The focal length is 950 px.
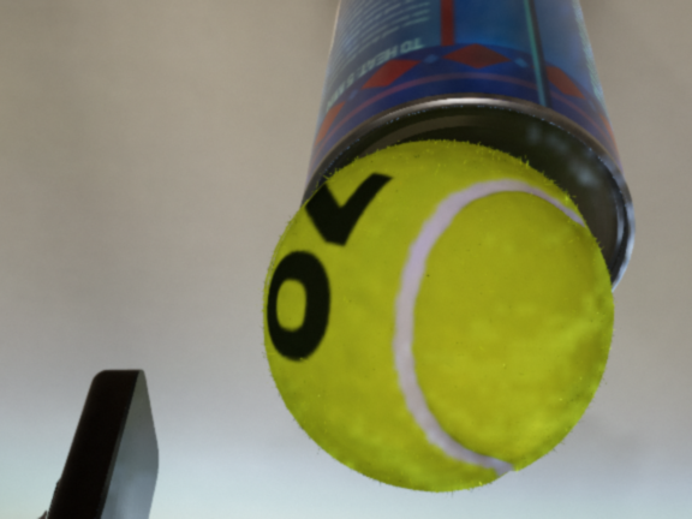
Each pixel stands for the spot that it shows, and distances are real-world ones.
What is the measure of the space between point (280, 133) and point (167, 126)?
0.039 m

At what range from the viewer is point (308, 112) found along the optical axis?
1.060ft

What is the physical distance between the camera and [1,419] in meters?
0.441

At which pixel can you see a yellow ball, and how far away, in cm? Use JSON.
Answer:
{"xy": [394, 358], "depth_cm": 15.3}

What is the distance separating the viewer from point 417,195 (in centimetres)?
15.9

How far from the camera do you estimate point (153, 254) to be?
1.212ft

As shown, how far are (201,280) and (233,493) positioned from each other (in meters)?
0.138

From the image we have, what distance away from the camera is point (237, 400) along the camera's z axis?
421mm

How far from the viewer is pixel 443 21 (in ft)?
0.696

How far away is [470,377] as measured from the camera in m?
0.152

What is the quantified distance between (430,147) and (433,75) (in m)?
0.029

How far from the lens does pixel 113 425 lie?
13.3 cm

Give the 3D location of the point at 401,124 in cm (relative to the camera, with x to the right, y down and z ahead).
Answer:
(1.1, -2.7, 19.3)

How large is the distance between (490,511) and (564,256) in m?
0.328

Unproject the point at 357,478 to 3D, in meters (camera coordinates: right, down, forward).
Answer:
(0.005, 0.104, 0.452)

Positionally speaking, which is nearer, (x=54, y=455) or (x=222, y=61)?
(x=222, y=61)

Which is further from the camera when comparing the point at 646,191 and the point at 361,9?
the point at 646,191
